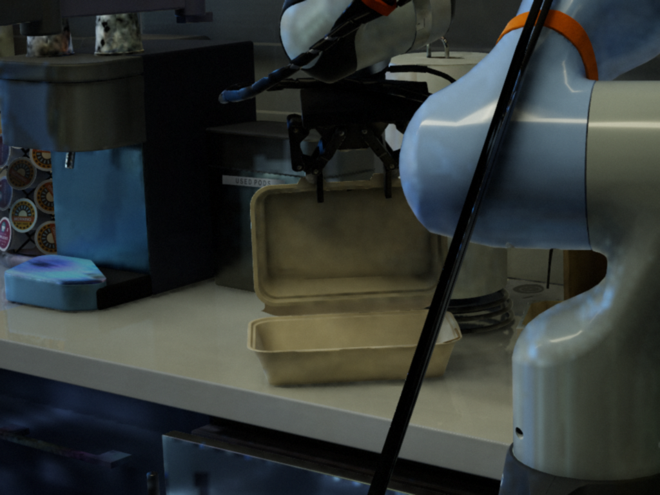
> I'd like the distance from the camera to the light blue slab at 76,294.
7.1 feet
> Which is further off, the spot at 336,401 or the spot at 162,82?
the spot at 162,82
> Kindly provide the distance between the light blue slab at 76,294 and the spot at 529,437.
3.8 feet
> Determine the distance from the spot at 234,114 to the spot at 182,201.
0.5 feet
